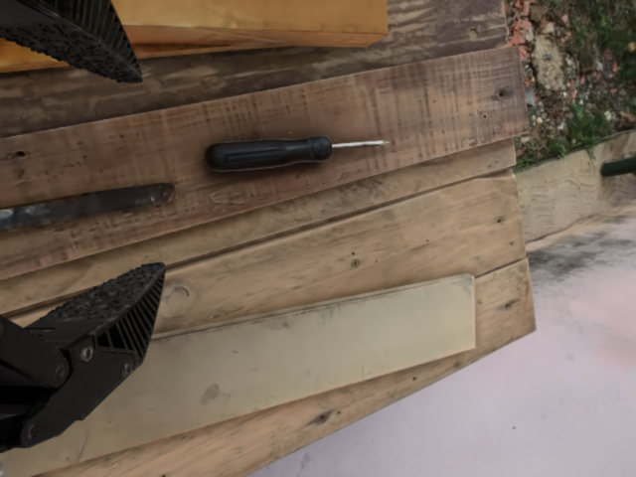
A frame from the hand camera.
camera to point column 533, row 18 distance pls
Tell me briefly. Around 146.6 cm.
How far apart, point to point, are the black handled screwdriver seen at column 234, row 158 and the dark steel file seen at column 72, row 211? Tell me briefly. 10.5 cm or so.
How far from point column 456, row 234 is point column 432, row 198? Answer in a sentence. I get 4.6 cm.
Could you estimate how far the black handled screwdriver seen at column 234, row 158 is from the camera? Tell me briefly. Approximately 24.6 cm.
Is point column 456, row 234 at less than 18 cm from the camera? nope
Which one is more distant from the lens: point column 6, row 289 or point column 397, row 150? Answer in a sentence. It's point column 397, row 150.
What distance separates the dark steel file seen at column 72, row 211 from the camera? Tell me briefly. 23.1 cm or so.
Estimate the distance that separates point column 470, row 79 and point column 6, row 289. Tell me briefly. Straight line: 38.8 cm.
